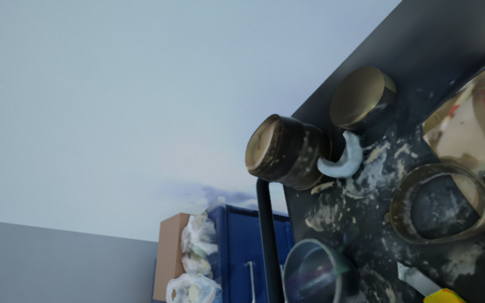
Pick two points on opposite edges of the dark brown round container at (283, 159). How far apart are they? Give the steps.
Actual size ≈ 11.5 cm
Edge pixels: (275, 182), (298, 120)
Apparent size = sqrt((298 - 275)^2 + (182 - 120)^2) = 66 px
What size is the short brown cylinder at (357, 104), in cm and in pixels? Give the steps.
Actual size ≈ 9.8 cm
Edge pixels: (341, 127), (382, 72)
Apparent size = sqrt((382 - 341)^2 + (127 - 72)^2) = 69 px
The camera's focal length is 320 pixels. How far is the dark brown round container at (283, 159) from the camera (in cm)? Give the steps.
Distance = focal length * actual size / apparent size = 320 * 11.5 / 66 = 55.8 cm
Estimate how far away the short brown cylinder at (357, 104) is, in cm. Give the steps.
Distance = focal length * actual size / apparent size = 320 * 9.8 / 69 = 45.4 cm
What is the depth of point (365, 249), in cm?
44.0
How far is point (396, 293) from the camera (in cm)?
38.7
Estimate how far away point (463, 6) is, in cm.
40.6
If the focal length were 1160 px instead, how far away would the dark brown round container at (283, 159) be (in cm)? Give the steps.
Distance = focal length * actual size / apparent size = 1160 * 11.5 / 66 = 202.1 cm
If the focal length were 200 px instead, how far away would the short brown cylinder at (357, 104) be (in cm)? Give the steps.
Distance = focal length * actual size / apparent size = 200 * 9.8 / 69 = 28.4 cm
